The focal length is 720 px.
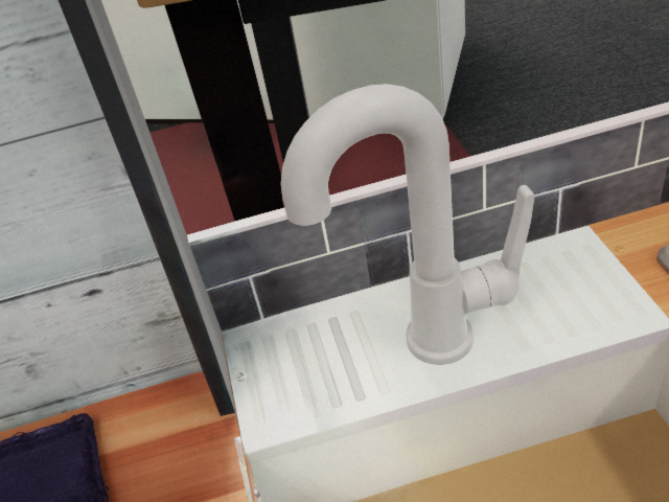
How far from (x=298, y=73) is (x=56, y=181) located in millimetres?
980

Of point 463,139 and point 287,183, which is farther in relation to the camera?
point 463,139

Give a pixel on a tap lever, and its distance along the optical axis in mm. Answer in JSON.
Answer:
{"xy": [497, 277], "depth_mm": 500}

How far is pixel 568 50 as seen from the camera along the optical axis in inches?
73.62

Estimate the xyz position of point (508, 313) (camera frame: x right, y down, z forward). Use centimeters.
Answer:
(13.2, 4.7, 54.8)

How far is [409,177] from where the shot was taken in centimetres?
43.2

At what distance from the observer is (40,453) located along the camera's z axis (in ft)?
1.635

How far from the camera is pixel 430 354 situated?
0.520m

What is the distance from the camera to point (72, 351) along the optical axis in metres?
0.502

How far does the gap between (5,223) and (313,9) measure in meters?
0.397

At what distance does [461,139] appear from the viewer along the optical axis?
1644 millimetres

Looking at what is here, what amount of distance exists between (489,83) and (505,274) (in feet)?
4.608

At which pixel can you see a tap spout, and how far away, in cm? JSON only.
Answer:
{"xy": [387, 113], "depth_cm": 38.3}

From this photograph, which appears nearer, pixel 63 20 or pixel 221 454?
pixel 63 20

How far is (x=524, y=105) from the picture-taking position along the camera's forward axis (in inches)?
67.39

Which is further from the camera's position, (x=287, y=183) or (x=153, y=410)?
(x=153, y=410)

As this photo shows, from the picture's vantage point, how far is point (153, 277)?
0.480m

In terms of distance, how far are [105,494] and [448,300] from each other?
0.262 m

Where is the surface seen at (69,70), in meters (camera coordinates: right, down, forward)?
(-0.141, -0.096, 0.378)
